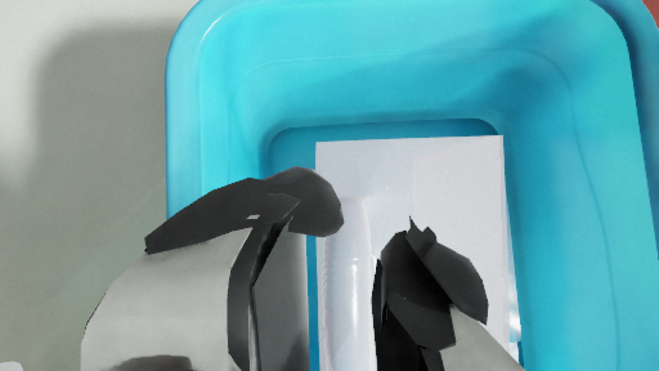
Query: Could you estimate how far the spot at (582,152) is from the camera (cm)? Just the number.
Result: 19.4
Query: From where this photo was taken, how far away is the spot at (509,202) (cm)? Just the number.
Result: 25.5
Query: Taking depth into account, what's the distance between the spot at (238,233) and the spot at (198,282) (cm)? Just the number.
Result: 0.9
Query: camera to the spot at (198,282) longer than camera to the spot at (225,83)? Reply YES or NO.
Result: NO
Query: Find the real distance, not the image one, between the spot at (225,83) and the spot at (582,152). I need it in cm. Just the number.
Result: 12.4
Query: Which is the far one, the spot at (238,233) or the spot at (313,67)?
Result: spot at (313,67)
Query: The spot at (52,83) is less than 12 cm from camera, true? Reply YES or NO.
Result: NO
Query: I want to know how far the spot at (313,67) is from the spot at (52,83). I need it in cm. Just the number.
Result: 13.9
